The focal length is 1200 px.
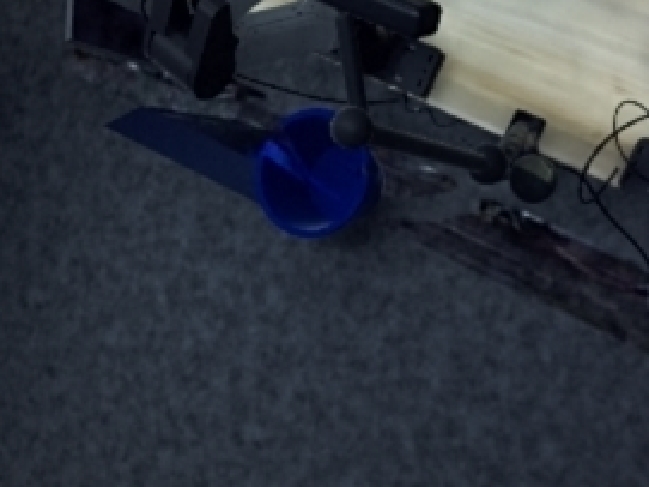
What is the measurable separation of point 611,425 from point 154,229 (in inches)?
46.25

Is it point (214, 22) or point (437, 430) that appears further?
point (437, 430)

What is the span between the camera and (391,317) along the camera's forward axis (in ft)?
8.376

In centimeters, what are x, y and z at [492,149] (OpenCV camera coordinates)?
(19.1, -10.6, 136.9)

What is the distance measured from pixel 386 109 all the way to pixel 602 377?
74.1cm

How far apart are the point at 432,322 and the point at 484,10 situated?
1026mm

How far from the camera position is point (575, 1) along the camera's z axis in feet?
5.050

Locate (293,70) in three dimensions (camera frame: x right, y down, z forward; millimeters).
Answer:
(-69, -389, 2729)

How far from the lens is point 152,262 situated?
2862mm

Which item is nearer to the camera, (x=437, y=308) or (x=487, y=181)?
(x=487, y=181)

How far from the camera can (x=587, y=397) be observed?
7.663 ft

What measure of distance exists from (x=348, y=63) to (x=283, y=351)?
1630 millimetres

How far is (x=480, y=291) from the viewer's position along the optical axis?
8.084ft

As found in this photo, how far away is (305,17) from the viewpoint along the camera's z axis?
1.463 meters

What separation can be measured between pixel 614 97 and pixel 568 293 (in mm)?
925

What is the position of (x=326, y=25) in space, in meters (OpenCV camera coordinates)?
(0.003, -0.268, 1.485)

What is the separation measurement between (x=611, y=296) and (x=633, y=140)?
2.940ft

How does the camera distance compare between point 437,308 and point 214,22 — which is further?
point 437,308

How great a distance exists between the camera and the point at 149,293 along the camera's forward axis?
2856mm

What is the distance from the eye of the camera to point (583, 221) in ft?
7.793

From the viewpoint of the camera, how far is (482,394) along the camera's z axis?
2439mm
